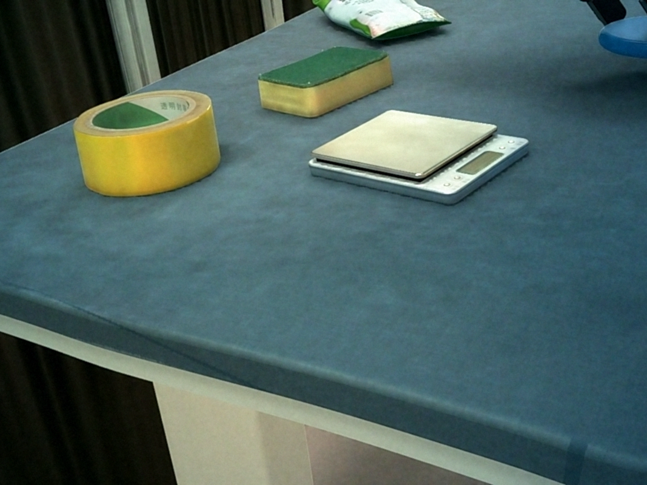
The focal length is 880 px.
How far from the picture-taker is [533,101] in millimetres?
719

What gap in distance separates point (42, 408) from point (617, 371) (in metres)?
0.741

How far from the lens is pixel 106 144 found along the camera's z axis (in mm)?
615

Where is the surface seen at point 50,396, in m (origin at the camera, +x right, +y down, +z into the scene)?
(-0.306, 0.172, 0.976)

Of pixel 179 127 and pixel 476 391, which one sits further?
pixel 179 127

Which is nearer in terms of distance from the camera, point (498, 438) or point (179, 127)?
point (498, 438)

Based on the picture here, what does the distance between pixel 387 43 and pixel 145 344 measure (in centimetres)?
56.1

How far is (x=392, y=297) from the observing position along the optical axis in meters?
0.464

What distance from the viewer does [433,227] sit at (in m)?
0.533

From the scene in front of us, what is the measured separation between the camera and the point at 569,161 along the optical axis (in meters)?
0.601

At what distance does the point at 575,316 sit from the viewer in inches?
16.92

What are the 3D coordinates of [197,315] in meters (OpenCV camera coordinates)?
(-0.068, 0.039, 0.470)

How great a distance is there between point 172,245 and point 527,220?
219 millimetres

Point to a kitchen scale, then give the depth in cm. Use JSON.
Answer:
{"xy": [364, 153], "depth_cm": 60.9}

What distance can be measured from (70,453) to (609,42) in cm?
73.2

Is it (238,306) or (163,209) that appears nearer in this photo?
(238,306)

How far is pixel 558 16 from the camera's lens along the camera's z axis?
962 millimetres

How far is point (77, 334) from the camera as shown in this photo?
19.83 inches
